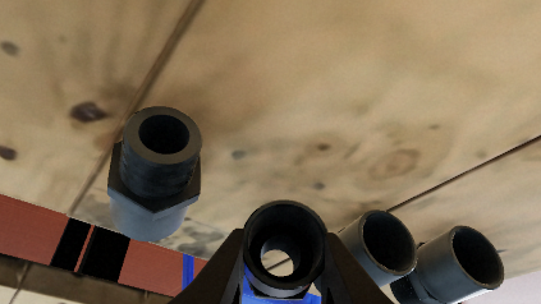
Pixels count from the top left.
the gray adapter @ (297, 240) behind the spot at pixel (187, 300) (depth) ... 57 mm
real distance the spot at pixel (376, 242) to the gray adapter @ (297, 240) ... 48 mm
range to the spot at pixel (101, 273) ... 622 mm
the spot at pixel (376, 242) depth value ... 158 mm
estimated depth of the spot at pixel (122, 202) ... 106 mm
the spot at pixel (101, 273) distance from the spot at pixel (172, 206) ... 603 mm
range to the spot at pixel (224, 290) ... 75 mm
